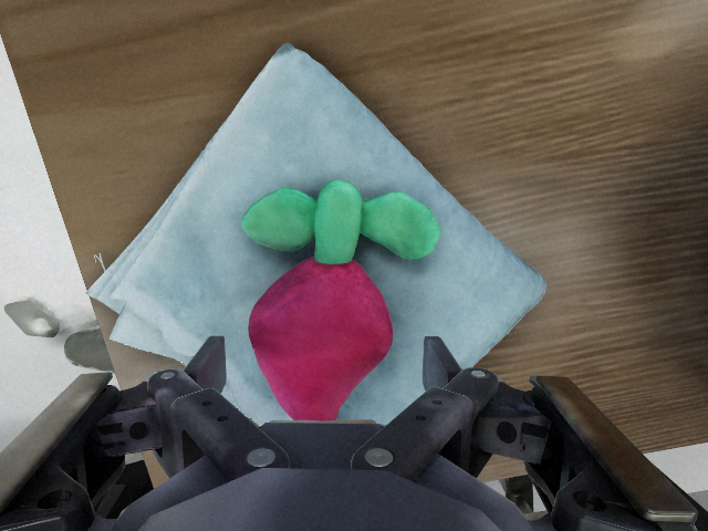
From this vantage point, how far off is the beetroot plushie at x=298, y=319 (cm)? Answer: ~17 cm
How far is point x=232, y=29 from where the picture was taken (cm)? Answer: ~20 cm
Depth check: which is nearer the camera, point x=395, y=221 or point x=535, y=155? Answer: point x=395, y=221
